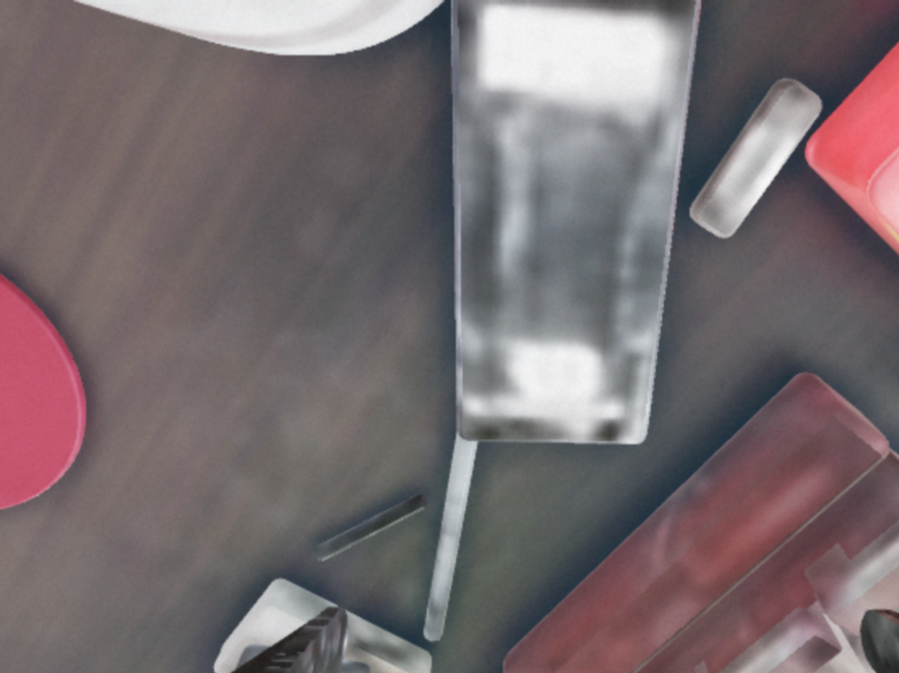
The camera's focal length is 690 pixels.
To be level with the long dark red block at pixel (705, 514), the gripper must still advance 0.095 metres.
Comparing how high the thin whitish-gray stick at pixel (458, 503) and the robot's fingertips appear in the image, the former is higher.
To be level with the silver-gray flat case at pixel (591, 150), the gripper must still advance 0.070 metres.
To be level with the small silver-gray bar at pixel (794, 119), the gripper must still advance 0.080 metres.
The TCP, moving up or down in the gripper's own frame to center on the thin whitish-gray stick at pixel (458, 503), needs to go 0.023 metres down.
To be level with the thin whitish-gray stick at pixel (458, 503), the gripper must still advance 0.109 metres.
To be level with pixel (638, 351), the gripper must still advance 0.083 metres.
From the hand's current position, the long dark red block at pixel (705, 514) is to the right.
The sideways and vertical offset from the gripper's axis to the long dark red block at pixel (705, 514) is 0.041 metres to the right and 0.022 metres down.
